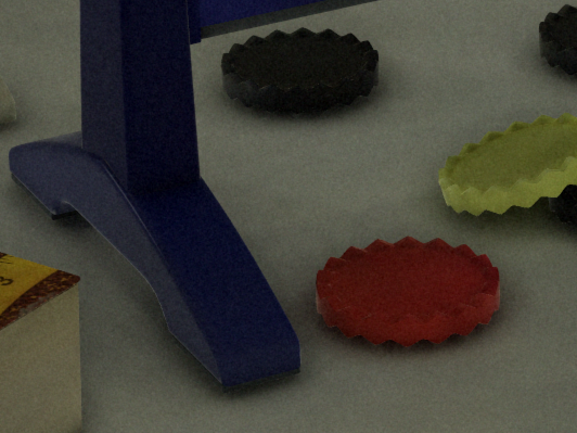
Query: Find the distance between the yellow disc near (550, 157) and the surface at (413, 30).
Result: I'd say 9.5cm.
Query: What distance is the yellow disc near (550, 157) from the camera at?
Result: Estimated at 60.9cm.
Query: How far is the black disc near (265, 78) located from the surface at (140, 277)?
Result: Approximately 8.2cm.
